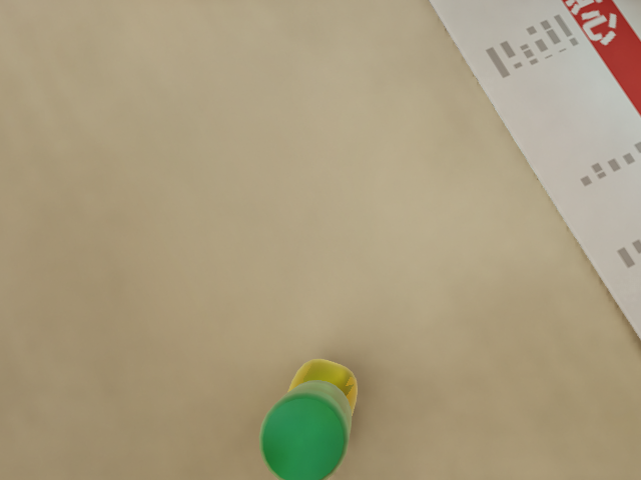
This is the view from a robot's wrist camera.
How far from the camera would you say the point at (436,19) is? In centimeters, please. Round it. 22
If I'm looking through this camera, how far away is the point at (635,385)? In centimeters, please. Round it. 19
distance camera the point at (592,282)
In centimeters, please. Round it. 20
